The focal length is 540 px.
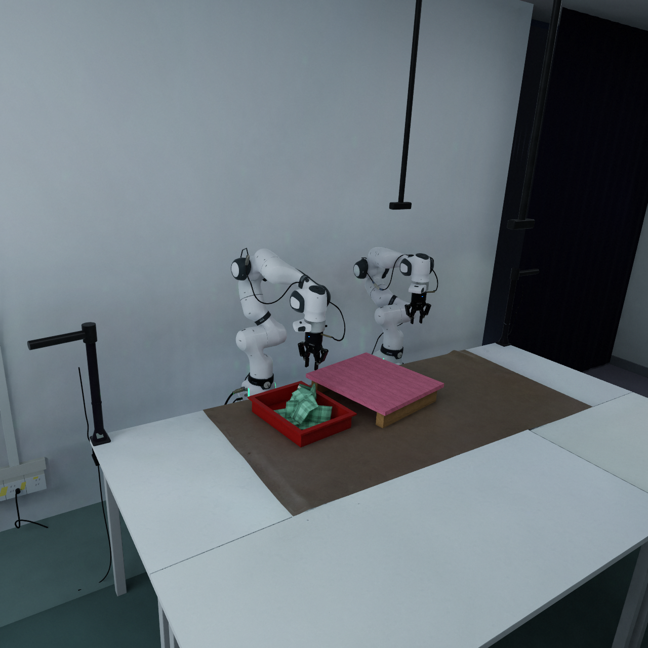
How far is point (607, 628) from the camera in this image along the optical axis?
2.270 metres

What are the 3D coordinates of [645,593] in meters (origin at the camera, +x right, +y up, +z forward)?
(1.193, -0.998, 2.000)

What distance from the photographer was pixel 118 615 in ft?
7.277

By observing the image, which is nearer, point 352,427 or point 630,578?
point 352,427

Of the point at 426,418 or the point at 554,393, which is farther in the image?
the point at 554,393

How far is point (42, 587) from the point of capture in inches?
91.77

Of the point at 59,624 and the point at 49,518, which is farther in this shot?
the point at 49,518

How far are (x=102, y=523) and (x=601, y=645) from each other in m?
2.326

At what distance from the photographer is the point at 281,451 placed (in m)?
2.066

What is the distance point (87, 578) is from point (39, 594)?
19.2 cm

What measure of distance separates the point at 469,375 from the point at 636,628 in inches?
49.31

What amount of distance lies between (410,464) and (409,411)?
1.296 ft

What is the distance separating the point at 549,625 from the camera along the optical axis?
7.435 ft

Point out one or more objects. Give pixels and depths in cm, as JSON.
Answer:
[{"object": "pink platform", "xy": [406, 387], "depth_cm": 243.9}, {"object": "tub", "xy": [266, 413], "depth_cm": 225.9}]

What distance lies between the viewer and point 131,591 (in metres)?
2.337

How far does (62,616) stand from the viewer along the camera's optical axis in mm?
2201

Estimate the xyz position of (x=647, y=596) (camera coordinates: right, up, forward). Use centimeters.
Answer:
(119.8, -100.7, 199.5)

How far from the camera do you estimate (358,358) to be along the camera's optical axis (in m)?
2.734
